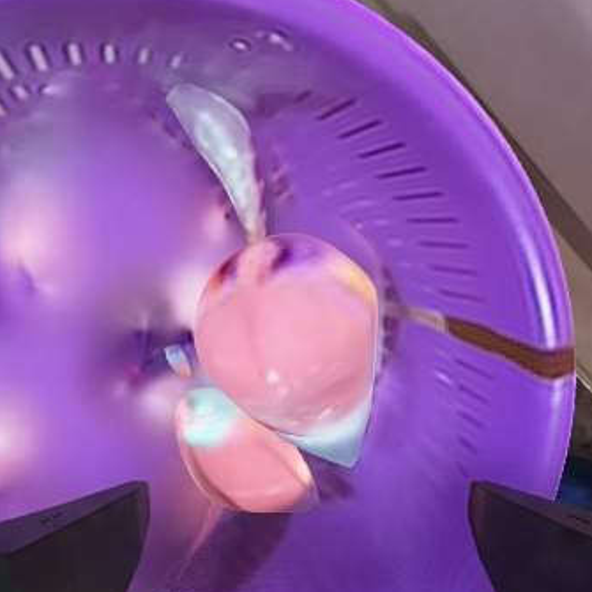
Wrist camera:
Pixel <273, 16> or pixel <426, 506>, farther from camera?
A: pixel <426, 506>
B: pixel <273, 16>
A
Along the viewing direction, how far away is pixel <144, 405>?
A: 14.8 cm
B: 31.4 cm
B
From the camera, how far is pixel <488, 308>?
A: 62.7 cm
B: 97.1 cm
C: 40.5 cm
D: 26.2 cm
D
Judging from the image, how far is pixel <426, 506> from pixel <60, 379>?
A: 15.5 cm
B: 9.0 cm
A
